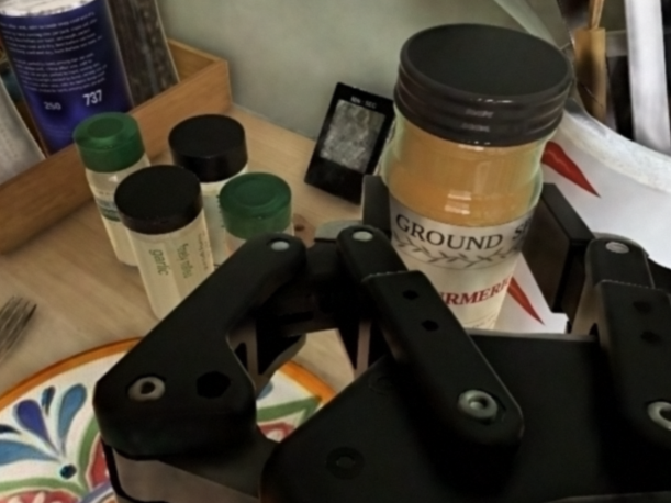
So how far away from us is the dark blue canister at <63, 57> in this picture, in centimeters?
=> 41.5cm
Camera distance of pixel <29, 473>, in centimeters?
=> 30.7cm
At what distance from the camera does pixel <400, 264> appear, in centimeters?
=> 11.7cm
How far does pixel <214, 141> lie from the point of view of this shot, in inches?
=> 13.9in
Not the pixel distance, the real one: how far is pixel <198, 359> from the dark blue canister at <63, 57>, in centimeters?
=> 40.6cm
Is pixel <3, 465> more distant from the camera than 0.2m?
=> yes
